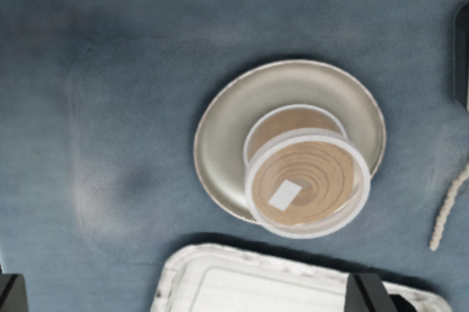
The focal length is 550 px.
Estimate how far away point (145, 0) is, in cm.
35.6
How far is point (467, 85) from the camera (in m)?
0.359
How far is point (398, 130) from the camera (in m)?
0.403
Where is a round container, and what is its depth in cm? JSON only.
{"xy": [299, 159], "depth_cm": 35.1}
